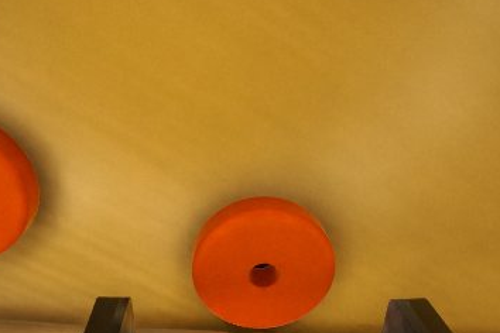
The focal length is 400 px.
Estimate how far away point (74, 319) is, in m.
0.12
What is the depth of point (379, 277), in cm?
11.7
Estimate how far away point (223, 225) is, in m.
0.10
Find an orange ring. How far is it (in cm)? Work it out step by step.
Position in the image: (307, 277)
Edge pixels: (192, 262), (336, 262)
Apparent size = 336 - 192 = 144 px
Physical size ≈ 3.6 cm
Depth = focal length * physical size / apparent size = 400 * 3.6 / 144 = 10.0 cm
